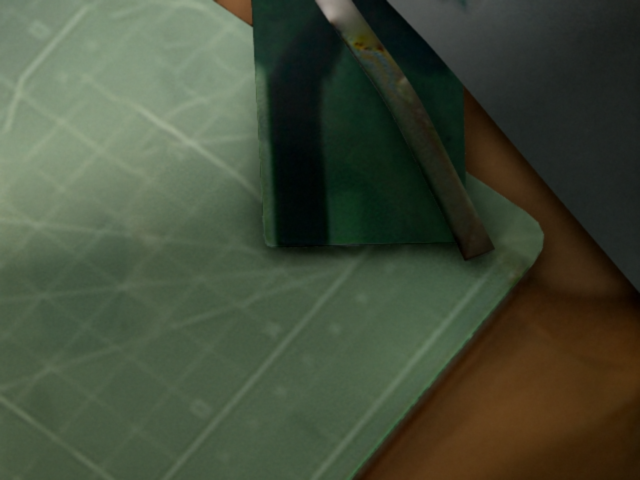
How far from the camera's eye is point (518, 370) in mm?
578

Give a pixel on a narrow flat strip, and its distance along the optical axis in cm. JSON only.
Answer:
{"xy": [392, 87], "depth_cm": 60.6}

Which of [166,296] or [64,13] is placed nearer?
[166,296]

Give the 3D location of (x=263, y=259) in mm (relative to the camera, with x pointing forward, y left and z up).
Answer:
(587, 13, -4)

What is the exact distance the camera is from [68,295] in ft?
1.909

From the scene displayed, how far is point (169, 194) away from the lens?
59.5 centimetres

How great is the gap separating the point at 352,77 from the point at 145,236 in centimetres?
6.5

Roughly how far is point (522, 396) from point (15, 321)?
11.6cm

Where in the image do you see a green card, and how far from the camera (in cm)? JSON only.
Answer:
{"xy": [332, 184], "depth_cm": 59.4}

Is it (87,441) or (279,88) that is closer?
(87,441)

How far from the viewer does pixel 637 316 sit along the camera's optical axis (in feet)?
1.919

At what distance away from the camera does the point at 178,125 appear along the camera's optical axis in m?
0.605

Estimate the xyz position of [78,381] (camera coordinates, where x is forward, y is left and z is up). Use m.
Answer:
(0.571, 0.054, -0.032)

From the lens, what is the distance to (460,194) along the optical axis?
0.592 m

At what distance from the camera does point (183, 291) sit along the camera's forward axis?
0.583 meters

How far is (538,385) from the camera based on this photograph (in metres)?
0.576

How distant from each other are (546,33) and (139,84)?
9.9cm

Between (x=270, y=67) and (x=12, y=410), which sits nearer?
(x=12, y=410)

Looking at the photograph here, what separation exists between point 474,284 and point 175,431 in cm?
7.7
